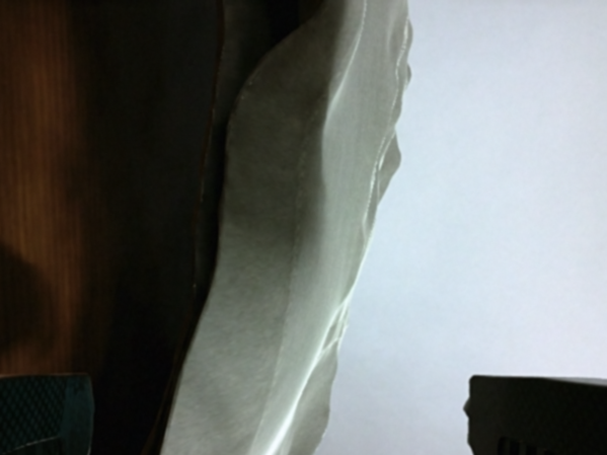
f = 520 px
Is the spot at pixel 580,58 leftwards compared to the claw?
no
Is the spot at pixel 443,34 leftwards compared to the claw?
no
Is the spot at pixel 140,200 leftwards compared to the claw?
yes
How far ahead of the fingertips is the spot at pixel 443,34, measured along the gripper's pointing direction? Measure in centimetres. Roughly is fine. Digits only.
34
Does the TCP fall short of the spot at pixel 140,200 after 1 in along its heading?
yes
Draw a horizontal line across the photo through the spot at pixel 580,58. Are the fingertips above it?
no
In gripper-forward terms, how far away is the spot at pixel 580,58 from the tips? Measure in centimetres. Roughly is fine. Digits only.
31
